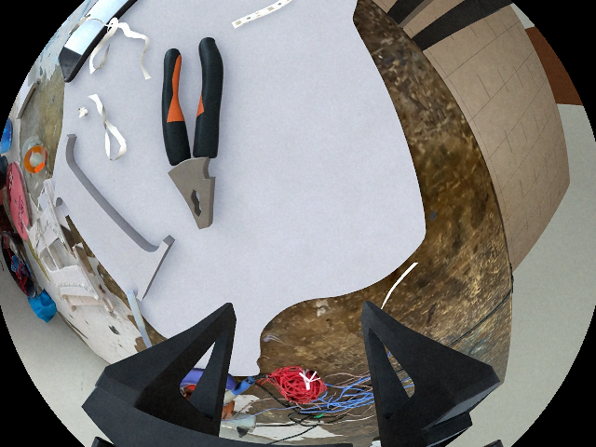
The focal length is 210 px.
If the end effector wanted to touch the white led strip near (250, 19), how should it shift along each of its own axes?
left: 4.0 cm, up: 19.9 cm, forward: 8.8 cm
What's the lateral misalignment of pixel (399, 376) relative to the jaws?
right: 20.2 cm
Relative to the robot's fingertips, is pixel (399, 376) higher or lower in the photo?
lower
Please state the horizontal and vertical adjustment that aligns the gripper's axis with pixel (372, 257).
right: 7.3 cm, down: 2.0 cm
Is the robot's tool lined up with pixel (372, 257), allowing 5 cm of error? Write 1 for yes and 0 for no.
0
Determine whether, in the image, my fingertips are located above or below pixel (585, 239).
below
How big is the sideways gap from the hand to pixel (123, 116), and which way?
left: 17.2 cm
